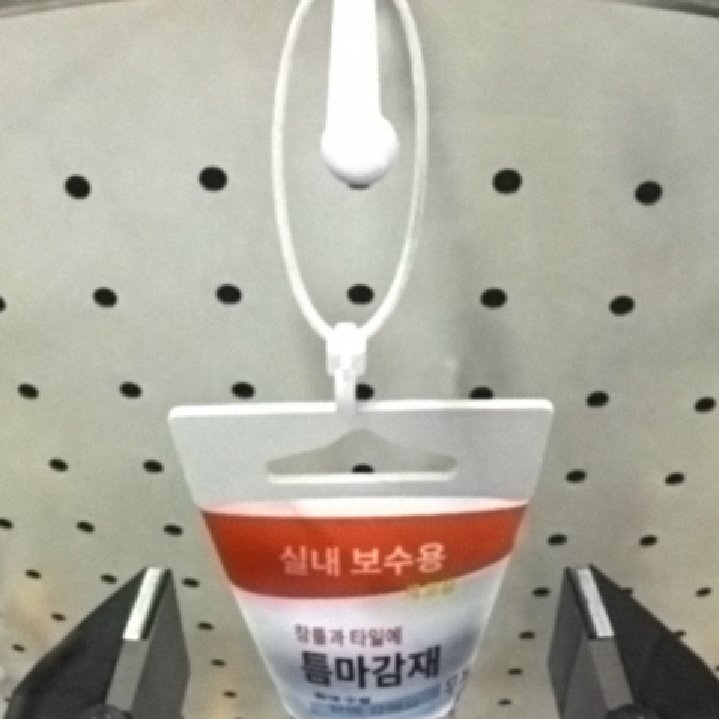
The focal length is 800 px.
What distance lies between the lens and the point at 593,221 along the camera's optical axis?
0.159 m

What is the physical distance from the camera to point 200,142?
15.2cm

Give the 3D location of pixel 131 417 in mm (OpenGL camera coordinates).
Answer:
(-59, -14, -203)

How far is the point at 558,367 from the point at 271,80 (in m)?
0.093

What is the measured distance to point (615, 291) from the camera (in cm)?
17.0

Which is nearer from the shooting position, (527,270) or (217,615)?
(527,270)

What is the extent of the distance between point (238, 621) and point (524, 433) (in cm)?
19.3

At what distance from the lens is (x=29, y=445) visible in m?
0.211

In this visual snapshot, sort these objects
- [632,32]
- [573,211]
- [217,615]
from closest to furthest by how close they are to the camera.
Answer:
[632,32] < [573,211] < [217,615]

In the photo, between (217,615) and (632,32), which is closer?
(632,32)

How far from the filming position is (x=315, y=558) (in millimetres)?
120

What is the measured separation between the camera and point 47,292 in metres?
0.177

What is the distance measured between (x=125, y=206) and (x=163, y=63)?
0.110ft

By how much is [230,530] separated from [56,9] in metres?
0.100

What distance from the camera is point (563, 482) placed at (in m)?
0.212

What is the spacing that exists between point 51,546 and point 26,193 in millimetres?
131

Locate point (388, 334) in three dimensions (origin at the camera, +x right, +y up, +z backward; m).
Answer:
(0.007, 0.006, -0.182)

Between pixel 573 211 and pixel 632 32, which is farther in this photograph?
pixel 573 211

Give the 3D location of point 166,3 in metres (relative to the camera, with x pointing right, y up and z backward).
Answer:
(-0.034, 0.065, -0.133)

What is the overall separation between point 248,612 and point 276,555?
2.0 centimetres

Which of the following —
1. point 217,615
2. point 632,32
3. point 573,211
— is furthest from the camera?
point 217,615

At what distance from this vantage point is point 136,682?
0.121 metres

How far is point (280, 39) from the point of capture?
0.453 ft
